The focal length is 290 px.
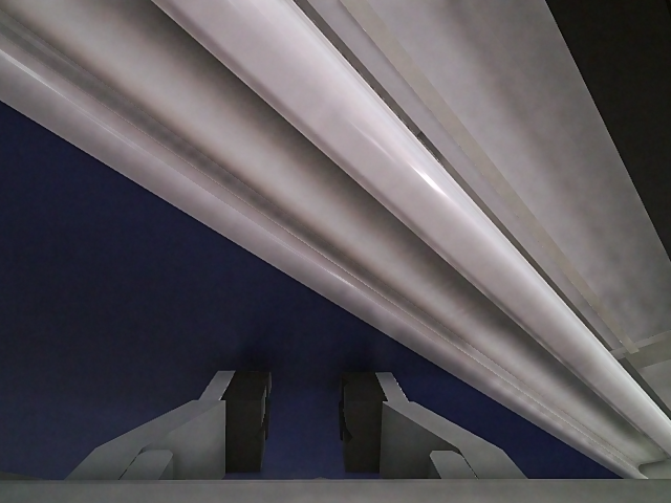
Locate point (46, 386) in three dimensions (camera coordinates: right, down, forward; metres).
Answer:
(-0.094, 0.044, 0.090)

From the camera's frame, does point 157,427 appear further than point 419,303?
No

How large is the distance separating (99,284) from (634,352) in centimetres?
32.8

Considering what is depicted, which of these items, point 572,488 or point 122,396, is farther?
point 122,396

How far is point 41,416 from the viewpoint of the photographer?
0.821ft

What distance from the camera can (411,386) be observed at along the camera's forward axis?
0.307 feet

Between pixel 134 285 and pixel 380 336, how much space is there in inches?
2.30

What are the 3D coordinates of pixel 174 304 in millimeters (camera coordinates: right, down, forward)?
(-37, 12, 66)

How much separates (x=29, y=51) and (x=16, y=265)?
41 millimetres

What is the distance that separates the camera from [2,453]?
314mm

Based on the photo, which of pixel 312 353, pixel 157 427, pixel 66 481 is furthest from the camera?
pixel 312 353

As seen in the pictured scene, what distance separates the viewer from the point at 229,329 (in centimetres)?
7.3

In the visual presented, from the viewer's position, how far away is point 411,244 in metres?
0.07

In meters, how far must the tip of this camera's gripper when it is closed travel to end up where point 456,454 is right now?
0.05

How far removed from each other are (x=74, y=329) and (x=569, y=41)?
17.2cm

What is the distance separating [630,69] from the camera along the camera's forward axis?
0.288 ft

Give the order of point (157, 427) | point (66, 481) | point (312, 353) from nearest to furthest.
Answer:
point (66, 481), point (157, 427), point (312, 353)

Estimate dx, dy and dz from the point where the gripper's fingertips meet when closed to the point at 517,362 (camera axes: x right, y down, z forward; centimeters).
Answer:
(7.4, -0.3, 2.1)

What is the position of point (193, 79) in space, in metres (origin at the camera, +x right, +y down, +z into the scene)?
(-0.024, -0.029, 0.048)

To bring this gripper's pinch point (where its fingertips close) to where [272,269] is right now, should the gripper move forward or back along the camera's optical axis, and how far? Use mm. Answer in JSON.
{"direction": "back", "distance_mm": 28}

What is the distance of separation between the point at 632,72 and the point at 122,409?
0.19m

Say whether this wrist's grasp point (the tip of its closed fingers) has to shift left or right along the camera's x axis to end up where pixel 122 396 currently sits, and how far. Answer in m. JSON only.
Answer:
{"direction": "left", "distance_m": 0.063}

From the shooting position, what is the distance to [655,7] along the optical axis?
0.07m

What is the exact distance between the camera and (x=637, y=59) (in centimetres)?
8.3

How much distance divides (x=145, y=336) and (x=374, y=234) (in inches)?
2.53

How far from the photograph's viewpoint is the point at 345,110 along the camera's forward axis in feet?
0.12
